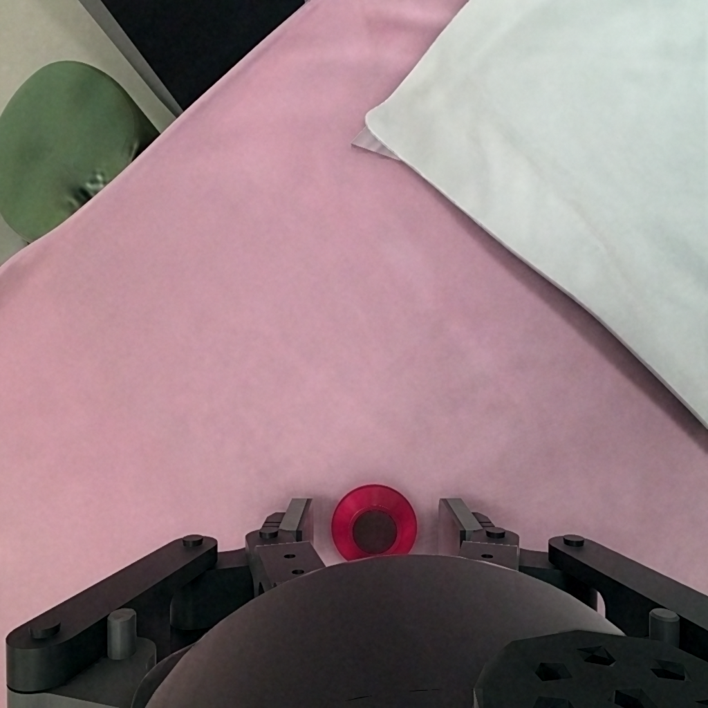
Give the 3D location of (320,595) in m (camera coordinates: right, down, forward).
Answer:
(-0.004, 0.026, 0.065)

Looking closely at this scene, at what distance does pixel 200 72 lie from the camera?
0.488m

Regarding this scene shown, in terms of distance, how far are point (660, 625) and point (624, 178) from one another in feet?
0.469

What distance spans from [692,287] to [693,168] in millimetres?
40

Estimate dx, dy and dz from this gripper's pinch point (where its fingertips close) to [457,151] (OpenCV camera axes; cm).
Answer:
(2.6, -12.4, 0.0)

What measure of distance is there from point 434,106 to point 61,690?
0.600ft

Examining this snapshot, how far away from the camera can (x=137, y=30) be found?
38.9cm

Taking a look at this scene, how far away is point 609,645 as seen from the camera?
0.062 ft

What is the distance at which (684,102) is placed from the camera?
0.202 m

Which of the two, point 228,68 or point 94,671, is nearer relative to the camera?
point 94,671

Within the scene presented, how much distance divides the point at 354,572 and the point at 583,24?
20.1 cm

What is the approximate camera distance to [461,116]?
0.652ft

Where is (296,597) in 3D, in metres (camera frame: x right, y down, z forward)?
(-0.006, 0.027, 0.066)

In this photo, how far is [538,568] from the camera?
0.149 meters

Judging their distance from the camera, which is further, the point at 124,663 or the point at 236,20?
the point at 236,20

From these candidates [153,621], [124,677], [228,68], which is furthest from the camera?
[228,68]

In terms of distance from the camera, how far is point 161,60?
1.425 ft

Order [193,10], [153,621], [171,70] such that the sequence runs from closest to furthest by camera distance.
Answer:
[153,621]
[193,10]
[171,70]

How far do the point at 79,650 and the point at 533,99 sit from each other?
196 mm

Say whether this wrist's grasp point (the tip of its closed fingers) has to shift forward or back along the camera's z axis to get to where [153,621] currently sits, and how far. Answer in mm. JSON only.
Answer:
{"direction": "back", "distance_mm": 71}

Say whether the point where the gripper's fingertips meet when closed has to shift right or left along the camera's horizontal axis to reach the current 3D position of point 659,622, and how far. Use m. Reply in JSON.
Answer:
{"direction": "right", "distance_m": 0.049}

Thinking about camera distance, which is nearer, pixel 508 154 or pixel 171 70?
pixel 508 154

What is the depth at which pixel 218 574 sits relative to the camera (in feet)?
0.487

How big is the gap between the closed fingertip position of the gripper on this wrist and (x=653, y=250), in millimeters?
130

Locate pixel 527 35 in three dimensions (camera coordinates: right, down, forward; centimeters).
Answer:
(5.7, -10.4, 19.9)

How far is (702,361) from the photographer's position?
202mm

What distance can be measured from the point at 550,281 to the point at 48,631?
6.60 inches
